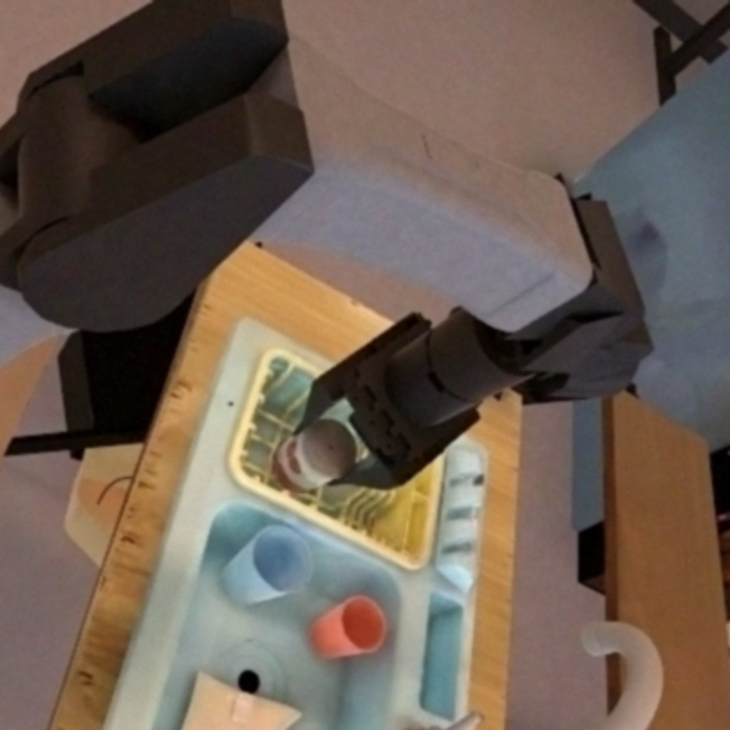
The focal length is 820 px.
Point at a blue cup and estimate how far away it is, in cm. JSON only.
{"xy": [273, 562], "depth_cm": 62.2}
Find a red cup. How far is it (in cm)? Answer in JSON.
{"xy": [349, 620], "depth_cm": 64.4}
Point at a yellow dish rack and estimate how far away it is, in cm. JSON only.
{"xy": [402, 510], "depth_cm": 66.8}
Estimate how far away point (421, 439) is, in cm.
55.8
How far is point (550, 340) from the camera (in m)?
0.426
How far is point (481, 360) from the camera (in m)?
0.470
